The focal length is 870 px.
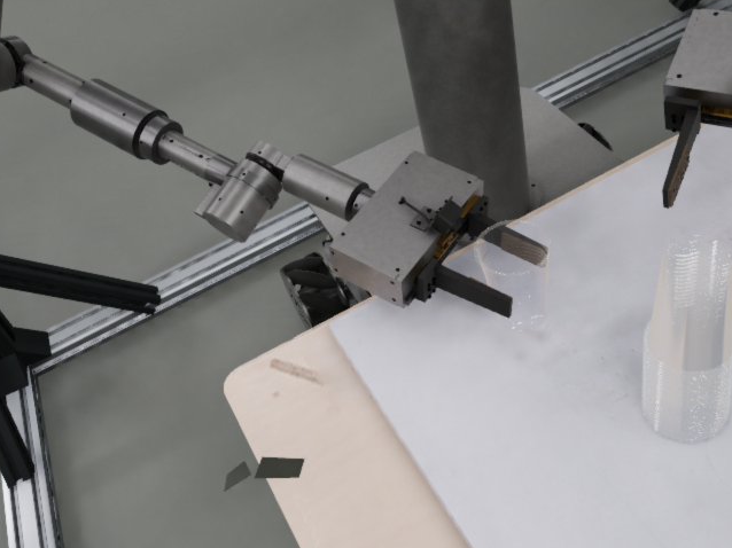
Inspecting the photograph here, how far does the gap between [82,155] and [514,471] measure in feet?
6.240

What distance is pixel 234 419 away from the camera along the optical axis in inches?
64.48

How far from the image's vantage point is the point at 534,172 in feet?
4.899

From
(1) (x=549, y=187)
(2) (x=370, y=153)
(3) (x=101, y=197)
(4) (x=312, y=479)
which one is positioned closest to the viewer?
(4) (x=312, y=479)

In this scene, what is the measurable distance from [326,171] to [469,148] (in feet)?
1.456

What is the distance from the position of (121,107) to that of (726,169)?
65.4 cm

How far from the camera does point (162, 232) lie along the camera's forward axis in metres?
2.055

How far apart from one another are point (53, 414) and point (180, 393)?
265 mm

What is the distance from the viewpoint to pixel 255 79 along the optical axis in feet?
7.947

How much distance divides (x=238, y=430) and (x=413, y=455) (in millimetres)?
907

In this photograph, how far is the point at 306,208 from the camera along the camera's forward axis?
1.936 meters

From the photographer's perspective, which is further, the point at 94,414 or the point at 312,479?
the point at 94,414

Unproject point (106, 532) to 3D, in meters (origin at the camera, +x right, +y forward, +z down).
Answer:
(-0.453, 1.529, 0.451)

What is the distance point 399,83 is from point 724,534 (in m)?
1.760

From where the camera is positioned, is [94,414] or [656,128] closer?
[94,414]

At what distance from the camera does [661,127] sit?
194.0cm

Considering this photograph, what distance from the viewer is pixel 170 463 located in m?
1.599

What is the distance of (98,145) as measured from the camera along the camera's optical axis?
2.362 meters

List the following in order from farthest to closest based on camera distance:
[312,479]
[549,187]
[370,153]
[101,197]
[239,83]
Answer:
[239,83] → [101,197] → [370,153] → [549,187] → [312,479]

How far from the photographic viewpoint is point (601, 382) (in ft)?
2.542

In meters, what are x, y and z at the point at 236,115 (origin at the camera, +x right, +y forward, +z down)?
(-0.344, 2.322, -0.423)

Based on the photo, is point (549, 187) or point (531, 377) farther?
point (549, 187)

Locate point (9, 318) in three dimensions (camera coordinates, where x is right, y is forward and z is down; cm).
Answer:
(-79.7, 196.1, 9.9)
